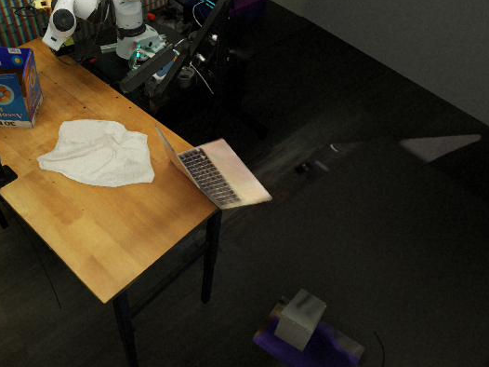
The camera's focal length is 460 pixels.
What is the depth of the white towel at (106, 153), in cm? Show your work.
Actual size ≈ 33.7 cm
Edge pixels: (54, 149), (149, 157)
Size in pixels = √((149 − 54)² + (157 − 149)²) = 95 px
Distance from the camera = focal length × actual size ÷ size in pixels = 460 × 33.7 ÷ 95 = 163.2 cm
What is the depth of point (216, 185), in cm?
149.7
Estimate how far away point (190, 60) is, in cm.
140.5
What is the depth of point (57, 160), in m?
1.561
